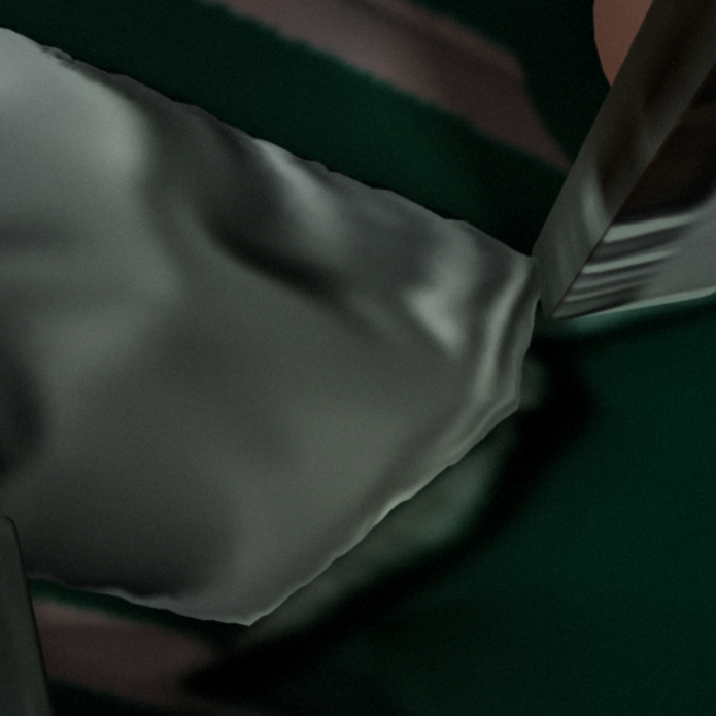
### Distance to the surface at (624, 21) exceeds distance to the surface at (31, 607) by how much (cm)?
~4.6 centimeters.

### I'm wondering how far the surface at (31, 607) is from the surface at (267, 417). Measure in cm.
~6.4 centimeters.

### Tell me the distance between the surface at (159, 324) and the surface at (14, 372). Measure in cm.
~3.2 centimeters.

